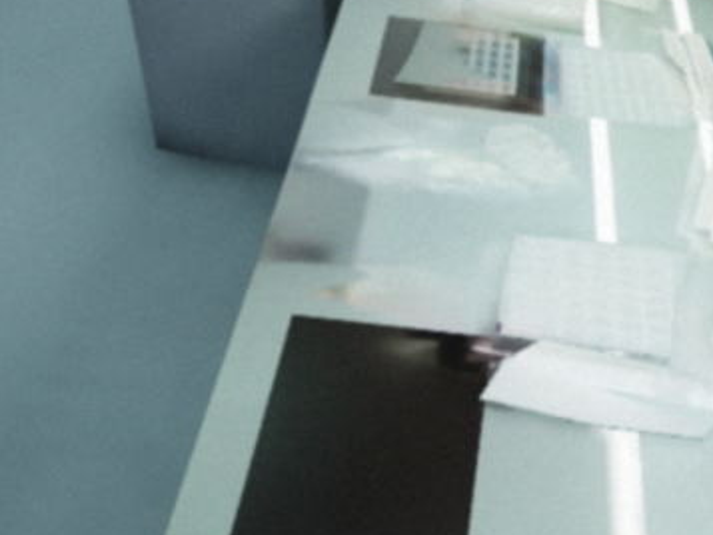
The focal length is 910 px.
[request] Give me the range from the camera to the pale folded packet seen at <532, 374>.
[reply] approximately 1.33 m
[request] Give me the range from the camera to the pale grid sheet seen at <646, 80>.
[reply] approximately 1.92 m
[request] Give me the range from the camera to point <130, 382>.
[reply] approximately 2.25 m
